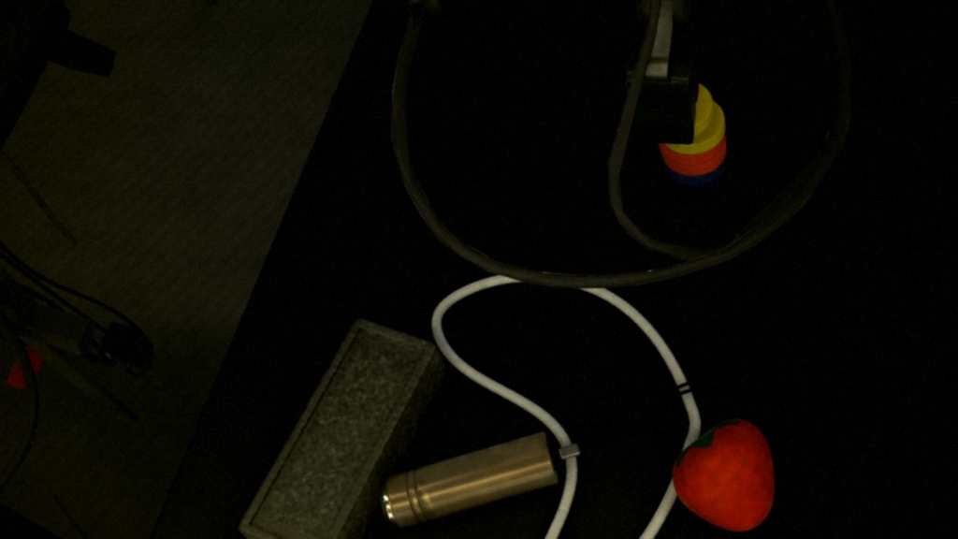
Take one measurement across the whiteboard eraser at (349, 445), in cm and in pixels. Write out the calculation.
Real span: about 5.5 cm
Edges: (299, 417), (394, 471)
Span in pixels = sqrt((394 - 299)^2 + (471 - 417)^2) = 109 px
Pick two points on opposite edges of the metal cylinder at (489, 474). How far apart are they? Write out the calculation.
Real span: about 8.8 cm
Edges: (381, 506), (556, 455)
Span in pixels = sqrt((556 - 381)^2 + (506 - 455)^2) = 182 px
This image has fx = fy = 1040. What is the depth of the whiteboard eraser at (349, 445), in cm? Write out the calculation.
Depth = focal length * real span / span in pixels = 1040 * 5.5 / 109 = 52.5 cm
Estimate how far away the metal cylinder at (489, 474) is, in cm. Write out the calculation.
Depth = focal length * real span / span in pixels = 1040 * 8.8 / 182 = 50.3 cm
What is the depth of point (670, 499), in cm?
49.2
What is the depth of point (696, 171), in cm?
58.0
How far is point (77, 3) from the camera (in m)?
1.96
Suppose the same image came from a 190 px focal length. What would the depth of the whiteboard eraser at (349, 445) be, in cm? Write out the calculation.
Depth = focal length * real span / span in pixels = 190 * 5.5 / 109 = 9.6 cm
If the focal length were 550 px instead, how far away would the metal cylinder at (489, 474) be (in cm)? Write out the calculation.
Depth = focal length * real span / span in pixels = 550 * 8.8 / 182 = 26.6 cm
